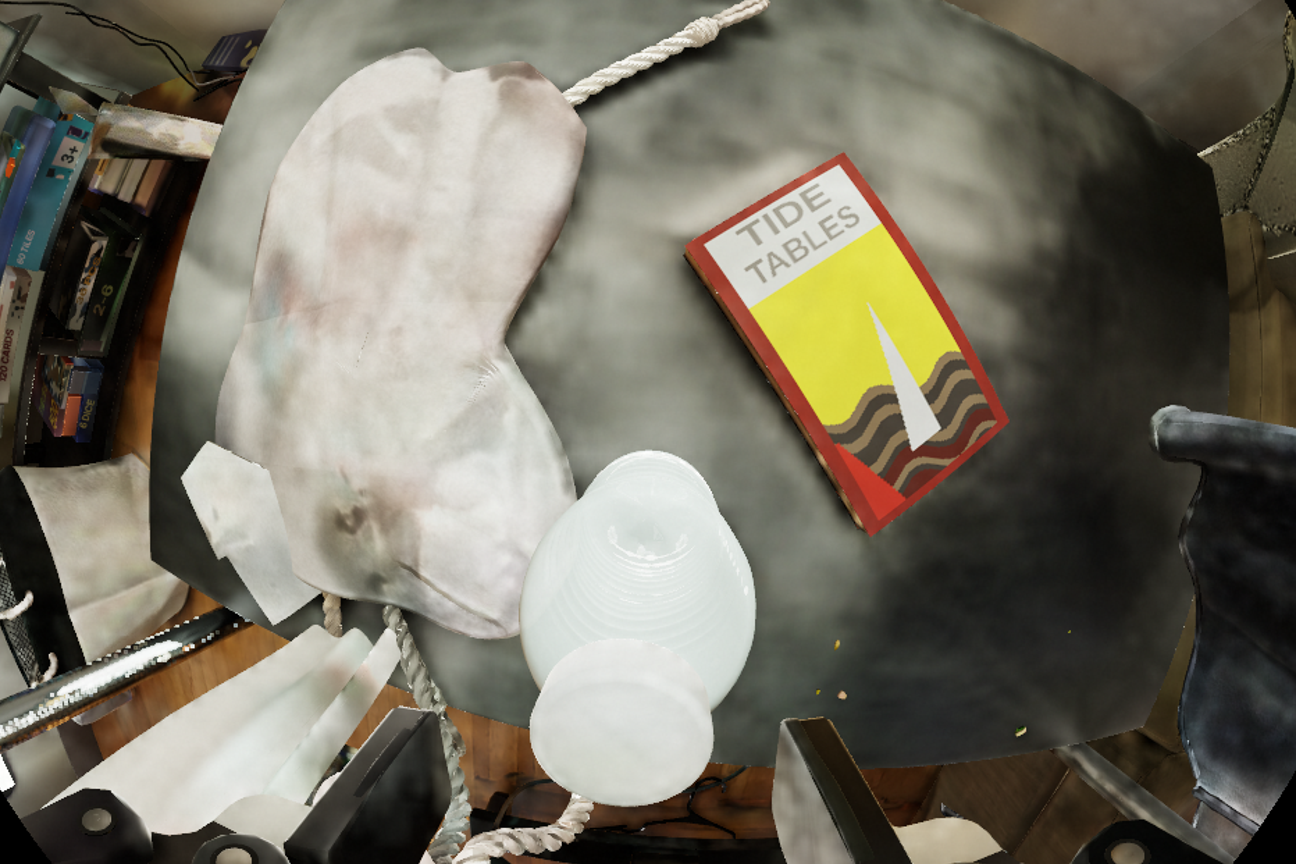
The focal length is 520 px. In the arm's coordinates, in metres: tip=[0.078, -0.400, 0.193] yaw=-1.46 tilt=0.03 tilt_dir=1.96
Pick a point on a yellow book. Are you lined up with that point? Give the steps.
Yellow book: pixel (889, 386)
Where the gripper would land: (642, 523)
Offset right in the picture ~ 0.128 m
Offset up in the picture ~ 0.070 m
Picture right, in the arm's axes = (cos(yaw), sin(yaw)) = (cos(-1.46), sin(-1.46)) = (0.111, -0.994)
Picture up, in the arm's axes = (-sin(yaw), cos(yaw)) = (0.994, 0.111)
Move = offset right * picture right + offset up * picture up = 0.128 * (0.111, -0.994) + 0.070 * (0.994, 0.111) = (0.084, -0.119) m
Target = tip + move = (0.078, -0.400) + (0.084, -0.119) = (0.162, -0.519) m
Distance to move = sqrt(0.084**2 + (-0.119)**2) = 0.146 m
Lined up (within 0.02 m)? 0.146 >= 0.02, so no
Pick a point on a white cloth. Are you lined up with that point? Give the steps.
White cloth: pixel (371, 253)
Where the gripper would land: (642, 523)
Offset right in the picture ~ -0.135 m
Offset up in the picture ~ 0.136 m
Picture right, in the arm's axes = (cos(yaw), sin(yaw)) = (cos(-1.46), sin(-1.46)) = (0.111, -0.994)
Picture up, in the arm's axes = (-sin(yaw), cos(yaw)) = (0.994, 0.111)
Move = offset right * picture right + offset up * picture up = -0.135 * (0.111, -0.994) + 0.136 * (0.994, 0.111) = (0.120, 0.149) m
Target = tip + move = (0.078, -0.400) + (0.120, 0.149) = (0.198, -0.251) m
Distance to move = sqrt(0.120**2 + 0.149**2) = 0.191 m
Lined up (within 0.02 m)? 0.191 >= 0.02, so no
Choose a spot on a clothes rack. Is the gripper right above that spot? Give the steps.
Clothes rack: pixel (145, 654)
Where the gripper would land: (642, 523)
Offset right in the picture ~ -0.309 m
Offset up in the picture ~ -0.097 m
Picture right, in the arm's axes = (cos(yaw), sin(yaw)) = (cos(-1.46), sin(-1.46)) = (0.111, -0.994)
Picture up, in the arm's axes = (-sin(yaw), cos(yaw)) = (0.994, 0.111)
Move = offset right * picture right + offset up * picture up = -0.309 * (0.111, -0.994) + (-0.097) * (0.994, 0.111) = (-0.131, 0.296) m
Target = tip + move = (0.078, -0.400) + (-0.131, 0.296) = (-0.053, -0.104) m
Distance to move = sqrt((-0.131)**2 + 0.296**2) = 0.324 m
Lined up (within 0.02 m)? 0.324 >= 0.02, so no
